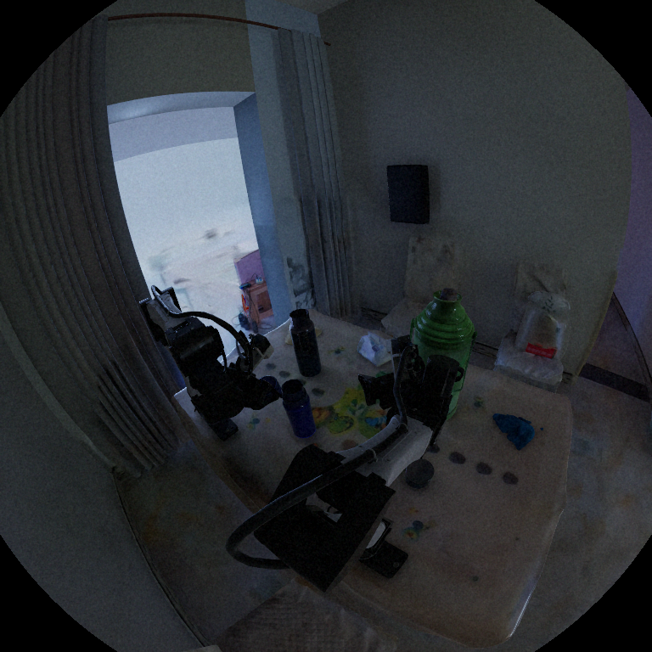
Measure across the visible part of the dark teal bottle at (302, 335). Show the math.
Physical size ≈ 24.9 cm
Opposite edges: (298, 309), (310, 376)
Size in pixels = √((310 - 298)² + (376 - 309)²) = 68 px
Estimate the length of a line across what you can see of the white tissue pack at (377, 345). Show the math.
Physical size ≈ 10.1 cm
Opposite edges: (367, 359), (383, 338)
Size in pixels = √((383 - 367)² + (359 - 338)²) = 26 px
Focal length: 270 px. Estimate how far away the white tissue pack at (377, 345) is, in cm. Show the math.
Depth = focal length × physical size / size in pixels = 270 × 10.1 / 26 = 104.9 cm
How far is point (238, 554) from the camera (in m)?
0.154
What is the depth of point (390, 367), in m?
0.950
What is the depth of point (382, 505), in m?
0.167
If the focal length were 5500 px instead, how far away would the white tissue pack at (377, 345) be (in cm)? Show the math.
Depth = focal length × physical size / size in pixels = 5500 × 10.1 / 26 = 2136.5 cm
